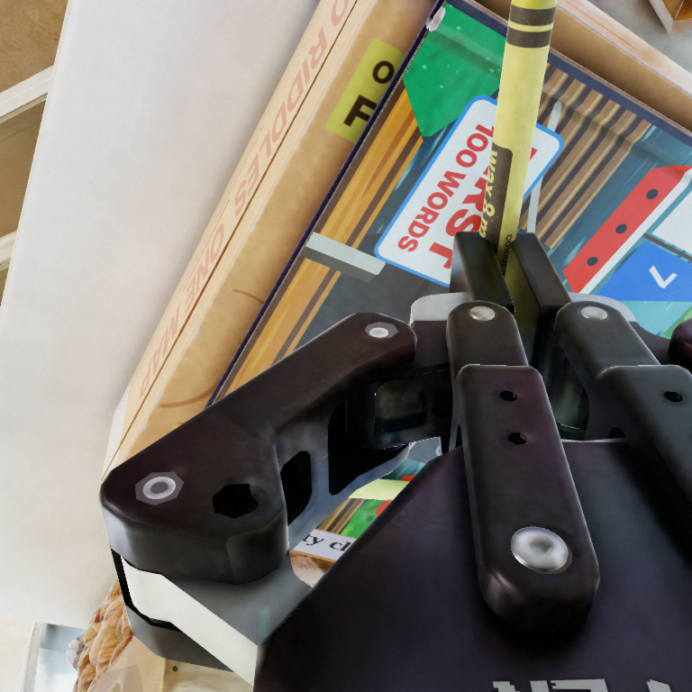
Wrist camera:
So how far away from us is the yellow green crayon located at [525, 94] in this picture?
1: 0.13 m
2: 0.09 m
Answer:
1
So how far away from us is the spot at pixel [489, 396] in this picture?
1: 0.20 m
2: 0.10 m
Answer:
2
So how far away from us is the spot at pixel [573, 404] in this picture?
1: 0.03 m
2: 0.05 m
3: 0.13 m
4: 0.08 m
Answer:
3
